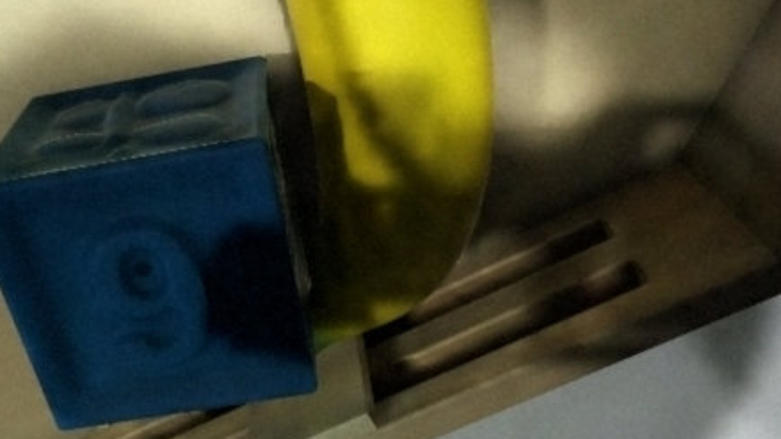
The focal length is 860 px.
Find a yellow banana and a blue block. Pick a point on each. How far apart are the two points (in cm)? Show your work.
Yellow banana: at (395, 191), depth ≈ 16.6 cm
Blue block: at (123, 246), depth ≈ 15.3 cm
Offset in the image plane ≈ 5.2 cm
Depth offset = 16.6 - 15.3 = 1.3 cm
Distance = √(offset in the image plane² + depth offset²) = √(5.2² + 1.3²) = 5.4 cm
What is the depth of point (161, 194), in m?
0.151
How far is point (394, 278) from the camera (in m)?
0.178
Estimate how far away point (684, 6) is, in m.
0.185
